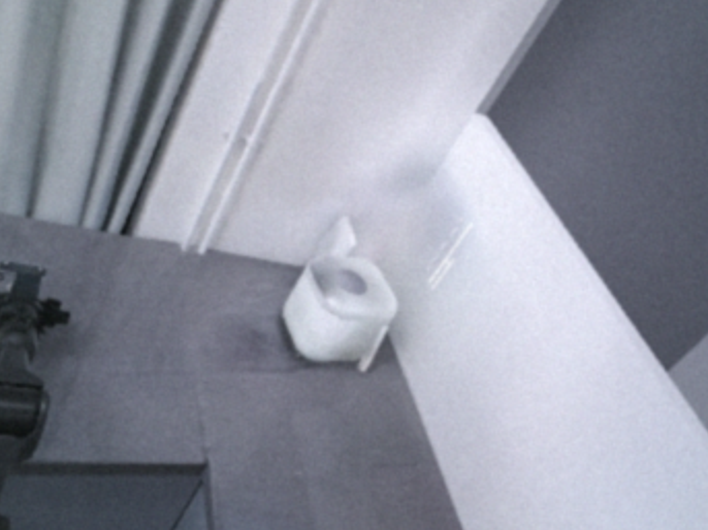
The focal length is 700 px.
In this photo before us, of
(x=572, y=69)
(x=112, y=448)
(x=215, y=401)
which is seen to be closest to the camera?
(x=112, y=448)

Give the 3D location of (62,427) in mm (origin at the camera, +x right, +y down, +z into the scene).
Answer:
(-514, 289, 1292)

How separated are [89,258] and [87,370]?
317mm

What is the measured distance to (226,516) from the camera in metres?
1.304

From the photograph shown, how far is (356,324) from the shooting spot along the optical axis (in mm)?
1624

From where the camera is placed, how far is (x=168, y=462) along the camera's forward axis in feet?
4.372

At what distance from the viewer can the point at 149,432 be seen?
1.363 metres

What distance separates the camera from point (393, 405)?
1.713 meters

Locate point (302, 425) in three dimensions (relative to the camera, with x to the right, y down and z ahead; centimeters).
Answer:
(-11.0, 34.8, 153.9)

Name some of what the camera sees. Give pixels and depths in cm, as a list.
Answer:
- rice cooker [335,302]: 158.4 cm

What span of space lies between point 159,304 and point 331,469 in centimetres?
53.0

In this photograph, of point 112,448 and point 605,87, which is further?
point 605,87

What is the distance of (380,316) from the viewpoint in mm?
1642

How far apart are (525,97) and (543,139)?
7.35 inches

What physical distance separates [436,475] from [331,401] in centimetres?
29.3

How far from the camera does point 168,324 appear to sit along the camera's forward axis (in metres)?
1.580

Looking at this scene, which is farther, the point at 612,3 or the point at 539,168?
the point at 539,168

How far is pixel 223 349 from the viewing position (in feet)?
5.249
